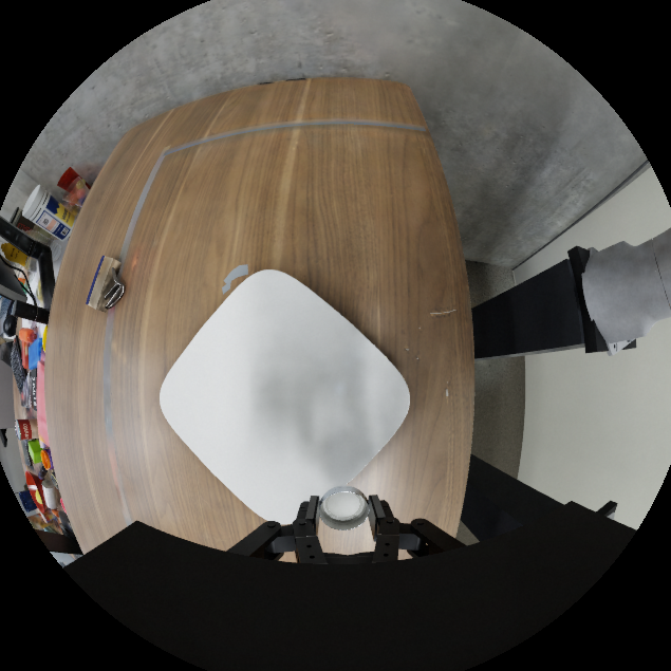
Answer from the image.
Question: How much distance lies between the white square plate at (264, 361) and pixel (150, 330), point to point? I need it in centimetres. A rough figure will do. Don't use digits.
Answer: sixteen centimetres

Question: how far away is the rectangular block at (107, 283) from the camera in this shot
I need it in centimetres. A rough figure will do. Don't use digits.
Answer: twenty-four centimetres

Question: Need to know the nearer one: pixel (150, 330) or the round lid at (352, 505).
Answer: the round lid at (352, 505)

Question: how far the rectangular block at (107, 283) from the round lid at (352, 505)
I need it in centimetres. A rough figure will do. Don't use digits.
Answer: forty-one centimetres

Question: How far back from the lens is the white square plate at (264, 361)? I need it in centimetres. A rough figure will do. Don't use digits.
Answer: twenty-four centimetres

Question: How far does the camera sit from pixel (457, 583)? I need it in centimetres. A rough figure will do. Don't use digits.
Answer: two centimetres

